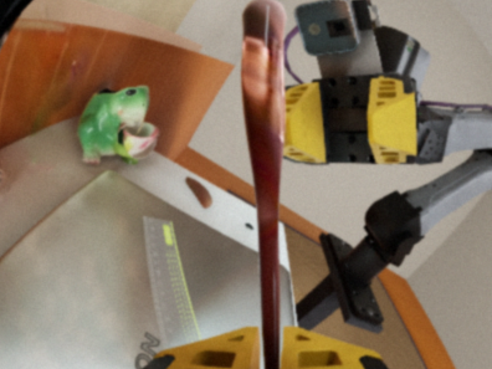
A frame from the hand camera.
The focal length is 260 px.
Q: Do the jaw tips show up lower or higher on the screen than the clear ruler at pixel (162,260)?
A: Lower
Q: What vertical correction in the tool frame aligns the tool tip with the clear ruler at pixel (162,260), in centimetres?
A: Down: 3.3 cm
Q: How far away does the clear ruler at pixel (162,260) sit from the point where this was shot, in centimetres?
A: 20.1 cm
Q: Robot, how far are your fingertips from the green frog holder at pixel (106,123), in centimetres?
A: 30.0 cm
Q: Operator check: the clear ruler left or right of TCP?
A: Left
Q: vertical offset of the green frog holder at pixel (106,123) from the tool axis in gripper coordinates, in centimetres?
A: Up: 8.5 cm
